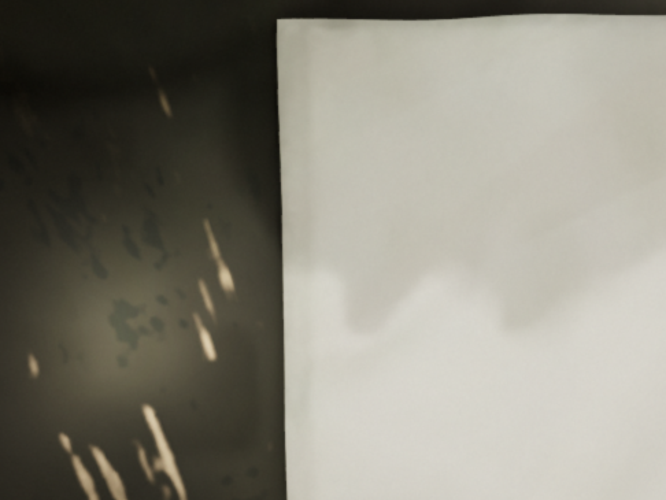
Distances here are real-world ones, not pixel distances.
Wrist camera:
The spot at pixel column 487, row 84 lies at a distance from the spot at pixel column 180, row 136 of about 6 centimeters.
The spot at pixel column 359, row 371 has a depth from the camera of 16 centimeters.
Taking depth into account, the spot at pixel column 478, row 178 and the spot at pixel column 355, row 473 are 7 centimeters apart.
The range from the camera to the spot at pixel column 478, row 178 is 15 centimeters.
The Euclidean distance from the spot at pixel column 359, row 371 to the spot at pixel column 385, row 71 measures 6 centimeters.
The spot at pixel column 385, row 71 appears at a camera distance of 14 centimeters.
